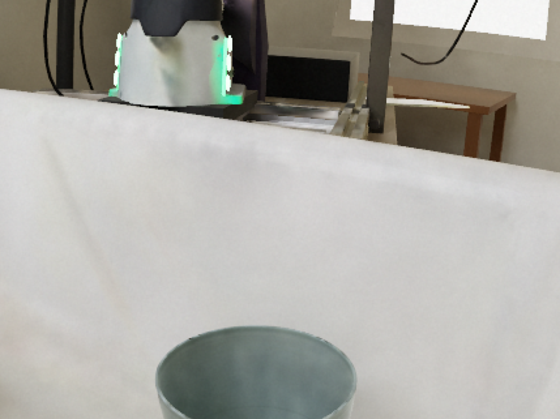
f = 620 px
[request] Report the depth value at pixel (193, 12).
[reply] 28.3 inches
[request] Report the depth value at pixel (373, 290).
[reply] 13.9 inches
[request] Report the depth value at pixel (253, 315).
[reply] 15.6 inches
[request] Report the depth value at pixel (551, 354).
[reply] 10.8 inches
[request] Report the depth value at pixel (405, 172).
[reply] 13.2 inches
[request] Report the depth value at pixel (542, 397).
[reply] 10.7 inches
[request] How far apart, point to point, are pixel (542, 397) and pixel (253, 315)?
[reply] 7.5 inches
